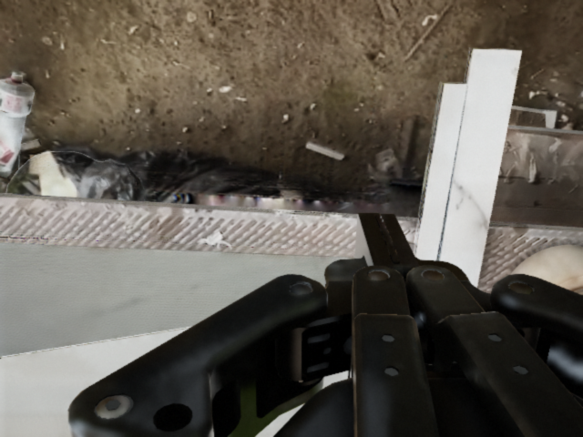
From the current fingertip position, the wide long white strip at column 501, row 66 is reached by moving 138mm to the right, 13mm up and 278mm forward.
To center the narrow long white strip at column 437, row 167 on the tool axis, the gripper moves 96mm to the right and 67mm down.
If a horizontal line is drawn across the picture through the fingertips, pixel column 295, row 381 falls below it.
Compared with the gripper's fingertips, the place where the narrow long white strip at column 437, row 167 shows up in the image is higher.
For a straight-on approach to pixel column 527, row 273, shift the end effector 183mm to the right and 161mm down.
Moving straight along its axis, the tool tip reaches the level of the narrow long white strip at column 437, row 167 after 273mm.
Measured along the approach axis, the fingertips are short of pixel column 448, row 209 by 275mm.
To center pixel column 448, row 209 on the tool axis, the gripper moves 110mm to the right and 105mm down.
